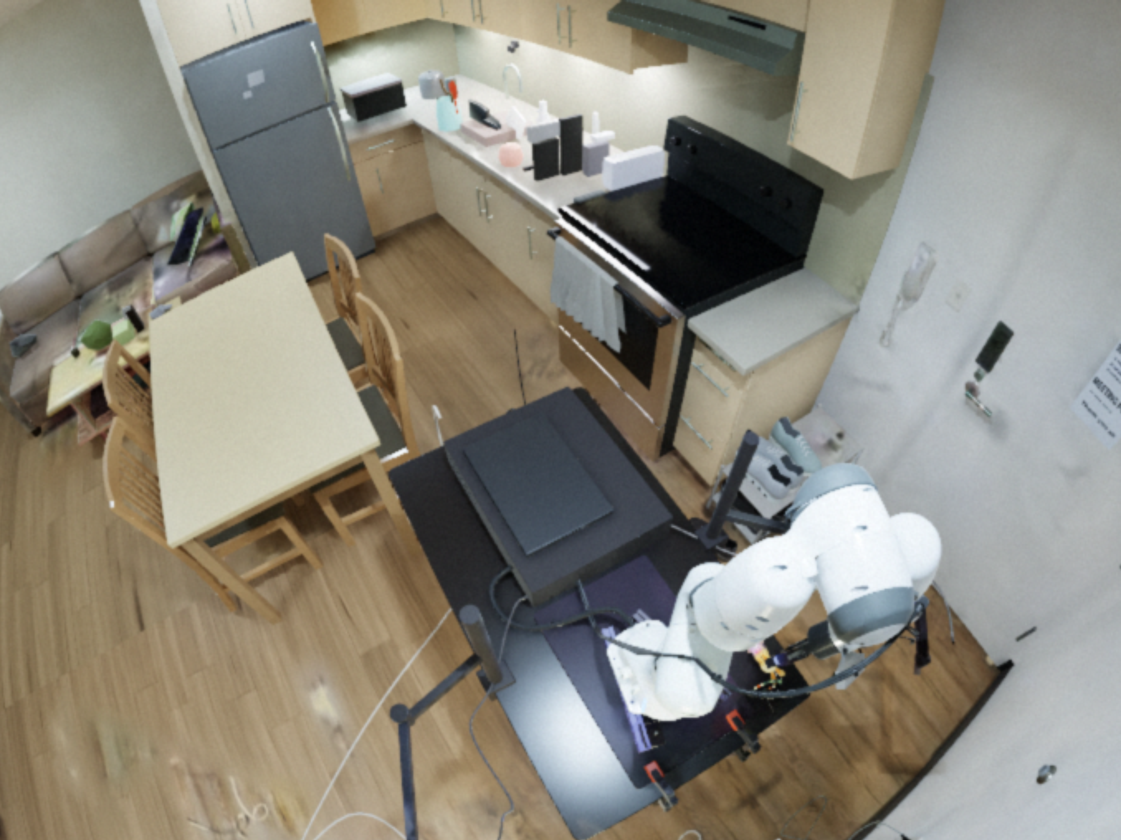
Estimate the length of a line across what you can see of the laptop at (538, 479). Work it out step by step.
Real span: about 22.6 cm
Edge pixels: (495, 505), (575, 458)
Apparent span = sqrt((575 - 495)^2 + (505 - 458)^2) = 93 px
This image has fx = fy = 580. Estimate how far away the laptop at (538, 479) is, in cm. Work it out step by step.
Distance from the camera = focal length * real span / apparent span = 580 * 22.6 / 93 = 140.9 cm
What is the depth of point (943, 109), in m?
1.131
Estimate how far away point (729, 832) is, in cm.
164.7
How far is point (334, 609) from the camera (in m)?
2.243
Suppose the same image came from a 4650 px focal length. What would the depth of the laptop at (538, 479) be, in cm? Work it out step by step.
Distance from the camera = focal length * real span / apparent span = 4650 * 22.6 / 93 = 1130.0 cm
